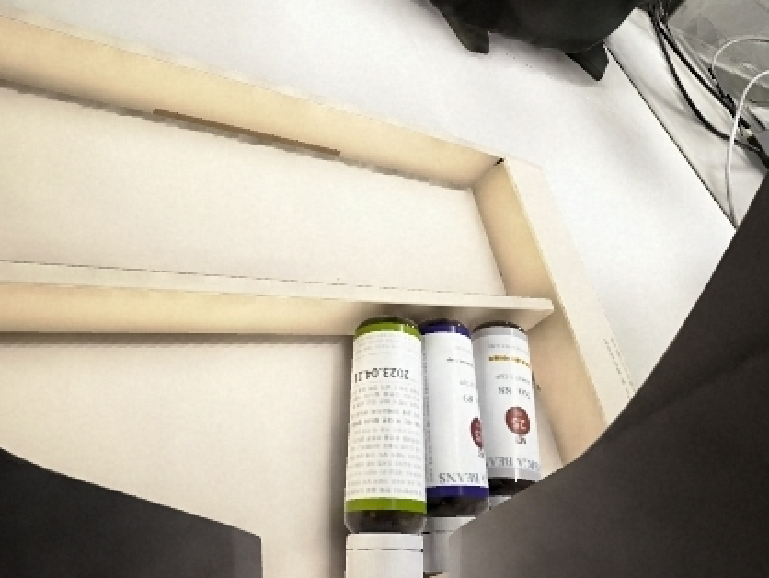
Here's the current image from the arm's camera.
1. How far from the tips of my gripper is the surface at x=383, y=24, in cm?
29.7
2. How far from the tips of my gripper is the white bottle at x=394, y=374, in cm?
6.4
3. How far from the tips of my gripper is the surface at x=2, y=435, in cm?
9.0
